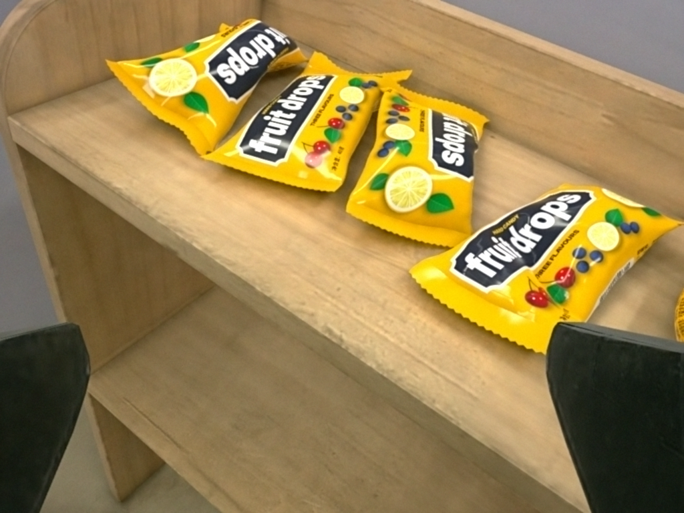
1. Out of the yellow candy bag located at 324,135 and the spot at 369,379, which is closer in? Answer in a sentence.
Between the yellow candy bag located at 324,135 and the spot at 369,379, the one more in the foreground is the spot at 369,379.
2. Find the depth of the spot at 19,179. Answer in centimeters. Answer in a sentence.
The distance from the camera to the spot at 19,179 is 32.4 centimeters.
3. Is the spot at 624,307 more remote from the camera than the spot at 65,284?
No
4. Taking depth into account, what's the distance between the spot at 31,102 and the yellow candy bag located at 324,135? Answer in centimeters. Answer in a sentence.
The direct distance between the spot at 31,102 and the yellow candy bag located at 324,135 works out to 15.1 centimeters.
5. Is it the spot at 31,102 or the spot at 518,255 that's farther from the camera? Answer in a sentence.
Seen from the camera, of the spot at 31,102 and the spot at 518,255 the further one is the spot at 31,102.
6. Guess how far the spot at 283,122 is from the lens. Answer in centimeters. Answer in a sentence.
The depth at the spot at 283,122 is 28.8 centimeters.
